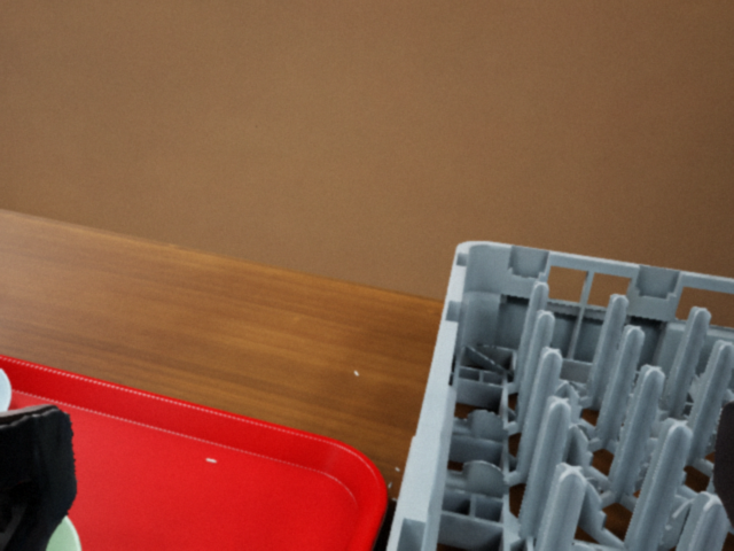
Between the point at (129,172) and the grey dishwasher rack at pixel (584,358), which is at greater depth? The point at (129,172), it's more distant.
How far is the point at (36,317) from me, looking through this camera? Roughly 533 millimetres.
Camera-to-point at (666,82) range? The camera is 533 millimetres from the point at (666,82).
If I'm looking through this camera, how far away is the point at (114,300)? Depth: 579 millimetres.
